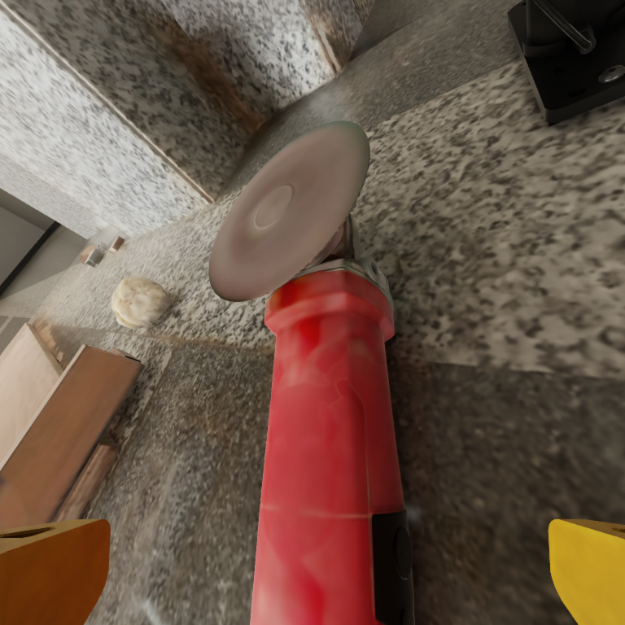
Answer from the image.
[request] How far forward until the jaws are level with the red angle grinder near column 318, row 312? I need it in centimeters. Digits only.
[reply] 9.5
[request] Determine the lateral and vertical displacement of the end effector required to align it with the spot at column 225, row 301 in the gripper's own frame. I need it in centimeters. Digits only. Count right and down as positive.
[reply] (-11.7, -8.0)
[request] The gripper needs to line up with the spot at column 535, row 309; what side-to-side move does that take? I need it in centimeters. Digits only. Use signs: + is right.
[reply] +12.4
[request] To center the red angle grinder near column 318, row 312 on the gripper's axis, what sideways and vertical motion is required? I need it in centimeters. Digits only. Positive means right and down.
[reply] (+0.1, -5.4)
